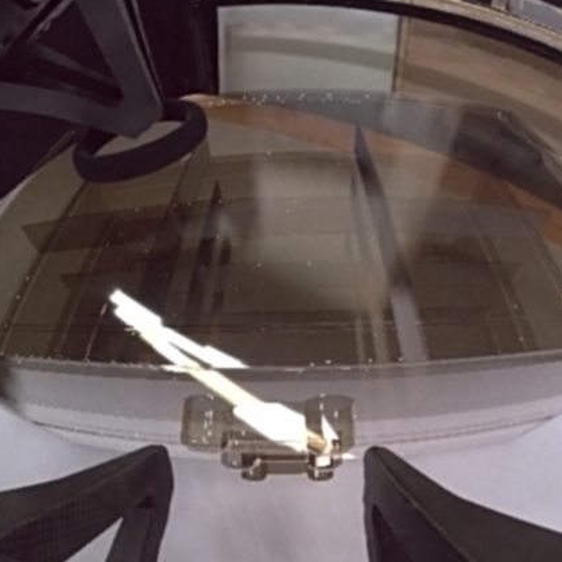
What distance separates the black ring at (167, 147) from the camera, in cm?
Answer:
roughly 8.8cm
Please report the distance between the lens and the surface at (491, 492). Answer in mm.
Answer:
roughly 114mm
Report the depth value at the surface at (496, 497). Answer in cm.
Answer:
roughly 11.2cm
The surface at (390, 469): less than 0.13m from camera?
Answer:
yes
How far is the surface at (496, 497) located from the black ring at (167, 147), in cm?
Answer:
roughly 19.0cm
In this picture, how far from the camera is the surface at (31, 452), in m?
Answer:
roughly 0.136m
